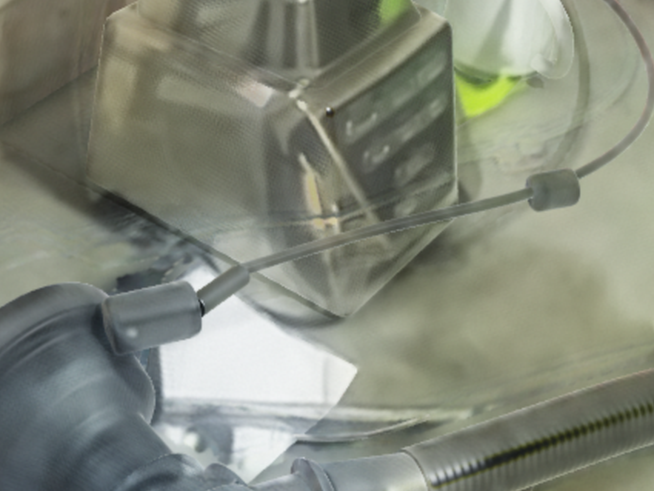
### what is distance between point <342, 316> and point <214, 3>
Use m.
0.178

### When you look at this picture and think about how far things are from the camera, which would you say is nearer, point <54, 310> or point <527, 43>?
point <54, 310>

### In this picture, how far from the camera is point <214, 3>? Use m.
0.859

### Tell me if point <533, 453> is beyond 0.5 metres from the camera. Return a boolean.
true

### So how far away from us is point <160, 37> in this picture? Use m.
0.880

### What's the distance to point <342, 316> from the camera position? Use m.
0.911

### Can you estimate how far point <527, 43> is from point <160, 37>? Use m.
0.275

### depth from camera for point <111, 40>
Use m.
0.892

